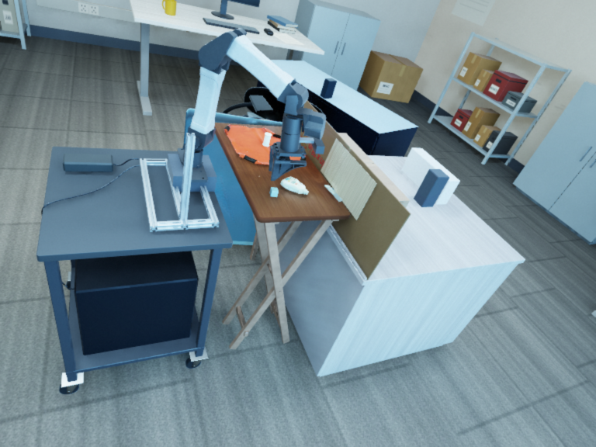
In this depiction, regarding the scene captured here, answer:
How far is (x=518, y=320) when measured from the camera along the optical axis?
2.273 metres

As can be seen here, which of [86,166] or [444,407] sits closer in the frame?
[86,166]

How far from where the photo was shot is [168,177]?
4.232 ft

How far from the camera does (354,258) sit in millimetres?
1273

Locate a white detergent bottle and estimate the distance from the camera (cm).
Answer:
(295, 185), 128.5 cm

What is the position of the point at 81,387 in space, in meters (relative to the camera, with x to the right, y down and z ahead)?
(-0.778, 0.588, 1.358)

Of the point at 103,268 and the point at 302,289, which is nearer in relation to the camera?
the point at 103,268

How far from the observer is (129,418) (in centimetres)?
132.0

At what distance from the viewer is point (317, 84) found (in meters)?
2.473

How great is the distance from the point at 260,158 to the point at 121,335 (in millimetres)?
791

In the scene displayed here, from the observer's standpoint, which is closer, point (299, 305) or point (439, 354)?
point (299, 305)

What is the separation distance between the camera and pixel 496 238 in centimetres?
164.0

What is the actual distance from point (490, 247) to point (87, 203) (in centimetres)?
149.2

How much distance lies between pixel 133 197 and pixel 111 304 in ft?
1.130

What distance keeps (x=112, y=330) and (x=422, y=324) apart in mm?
1215

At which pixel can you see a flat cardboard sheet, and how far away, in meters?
(363, 236), 1.236 meters

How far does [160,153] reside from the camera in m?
1.406

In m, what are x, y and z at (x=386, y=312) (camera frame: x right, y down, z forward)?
(0.335, 0.335, 1.428)

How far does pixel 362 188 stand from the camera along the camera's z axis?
1245 mm
